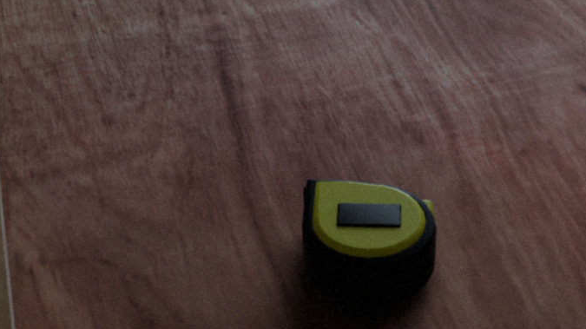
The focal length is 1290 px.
Input: What's the camera's distance to point 401,279?
Output: Its depth is about 63.2 centimetres.
Input: What's the camera's distance to point 216,3?
Output: Its depth is about 90.2 centimetres.
Input: What's the camera's distance to point 583,197?
Output: Its depth is about 71.2 centimetres.
Input: What's the camera's distance to point 539,98?
Output: Its depth is about 79.3 centimetres.
Input: What's the camera's distance to point 246,159?
Output: Its depth is about 75.2 centimetres.
Input: What's the camera's distance to point 163,203?
Output: Its depth is about 72.1 centimetres.
Input: how far is it point 583,197 to point 163,203
Output: ~23.3 centimetres
Input: Give the 3D distance separating point 401,279 and point 148,187.
Output: Straight line: 17.5 centimetres.
